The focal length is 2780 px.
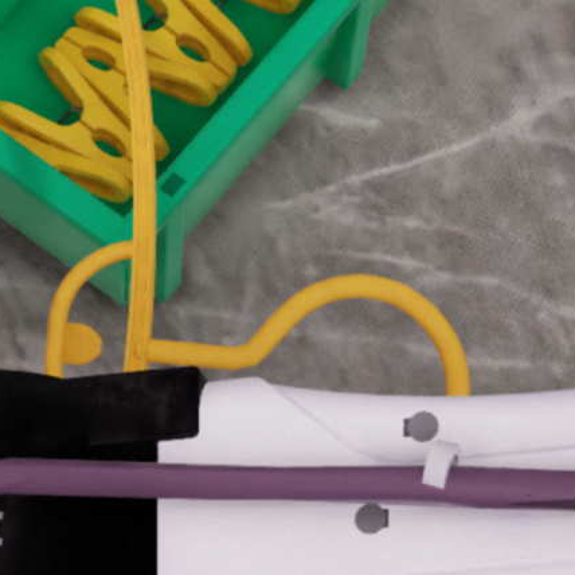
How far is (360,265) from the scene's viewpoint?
0.92 meters

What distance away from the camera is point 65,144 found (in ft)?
2.98

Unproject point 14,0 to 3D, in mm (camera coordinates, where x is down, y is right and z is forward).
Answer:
(-97, -92, 934)

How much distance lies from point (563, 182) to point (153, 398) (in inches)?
18.48

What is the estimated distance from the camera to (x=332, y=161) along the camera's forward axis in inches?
36.64

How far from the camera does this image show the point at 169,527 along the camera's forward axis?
0.47 meters

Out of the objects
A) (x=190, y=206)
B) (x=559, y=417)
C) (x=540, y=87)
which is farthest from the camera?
(x=540, y=87)

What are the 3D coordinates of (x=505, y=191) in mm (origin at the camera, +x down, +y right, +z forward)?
(-32, 73, 930)

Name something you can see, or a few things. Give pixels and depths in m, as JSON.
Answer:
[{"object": "yellow hanger", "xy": [414, 304], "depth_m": 0.748}]

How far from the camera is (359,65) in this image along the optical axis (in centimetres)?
93.3

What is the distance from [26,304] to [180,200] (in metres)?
0.09

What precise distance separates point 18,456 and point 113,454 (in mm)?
18

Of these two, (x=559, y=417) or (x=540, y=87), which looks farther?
(x=540, y=87)

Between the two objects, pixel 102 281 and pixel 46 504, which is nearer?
pixel 46 504

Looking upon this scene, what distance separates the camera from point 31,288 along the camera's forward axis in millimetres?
906

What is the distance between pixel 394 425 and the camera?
0.47 meters

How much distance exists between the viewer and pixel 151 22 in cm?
93.5

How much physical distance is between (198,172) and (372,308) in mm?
101
